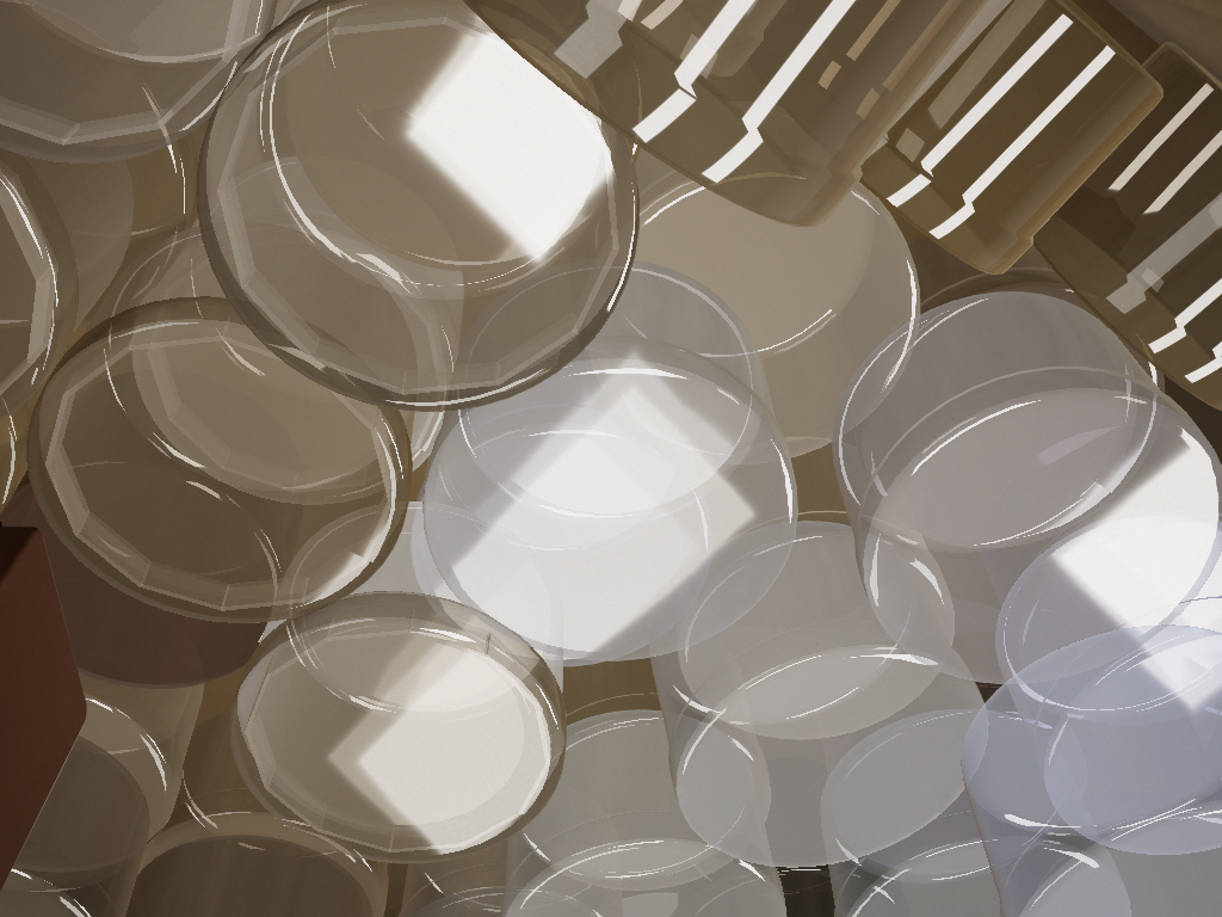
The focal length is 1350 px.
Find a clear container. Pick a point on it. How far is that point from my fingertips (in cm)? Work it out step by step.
Where the fingertips would meet: at (667, 621), depth: about 8.4 cm
Clear container: at (642, 426), depth: about 32.2 cm
Ahead = object depth - fingertip depth = 32.2 - 8.4 = 23.8 cm
Right of the fingertips: about 0.4 cm
Down from the fingertips: about -1.8 cm
Total distance = sqrt(ahead^2 + right^2 + down^2) = sqrt(23.8^2 + 0.4^2 + (-1.8)^2) = 23.9 cm
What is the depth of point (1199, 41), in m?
0.283
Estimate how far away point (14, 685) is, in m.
0.076
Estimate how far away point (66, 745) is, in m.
0.083
